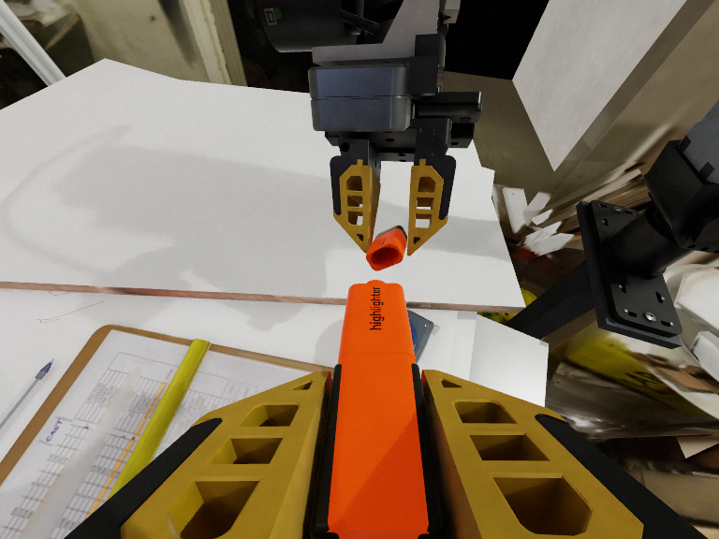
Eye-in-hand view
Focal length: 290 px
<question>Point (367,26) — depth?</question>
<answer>Roughly 18.1 cm.</answer>
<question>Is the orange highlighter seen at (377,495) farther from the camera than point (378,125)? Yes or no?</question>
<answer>No.</answer>
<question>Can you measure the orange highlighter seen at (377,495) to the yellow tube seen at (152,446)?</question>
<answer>Roughly 25.6 cm.</answer>
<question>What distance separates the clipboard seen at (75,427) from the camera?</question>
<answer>Roughly 23.2 cm.</answer>
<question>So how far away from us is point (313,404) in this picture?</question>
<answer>Roughly 6.8 cm.</answer>
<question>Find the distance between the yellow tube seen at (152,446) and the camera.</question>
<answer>Roughly 22.5 cm.</answer>
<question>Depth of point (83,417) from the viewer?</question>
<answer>Roughly 23.5 cm.</answer>
